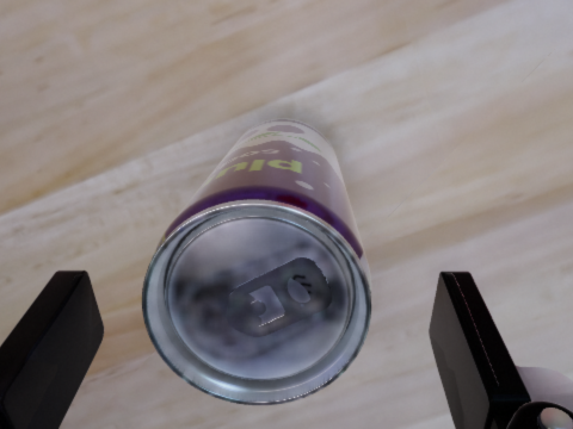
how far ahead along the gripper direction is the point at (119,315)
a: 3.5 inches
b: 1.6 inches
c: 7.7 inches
a

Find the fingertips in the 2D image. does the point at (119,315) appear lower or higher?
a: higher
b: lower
b

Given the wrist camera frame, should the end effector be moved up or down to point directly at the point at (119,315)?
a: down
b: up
a

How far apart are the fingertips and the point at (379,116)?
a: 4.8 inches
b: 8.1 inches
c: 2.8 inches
a

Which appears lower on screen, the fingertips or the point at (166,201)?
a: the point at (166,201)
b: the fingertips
b

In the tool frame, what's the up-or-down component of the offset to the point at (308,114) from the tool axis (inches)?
0.2 inches up

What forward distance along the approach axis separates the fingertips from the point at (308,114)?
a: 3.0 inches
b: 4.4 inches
b

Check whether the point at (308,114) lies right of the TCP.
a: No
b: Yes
b

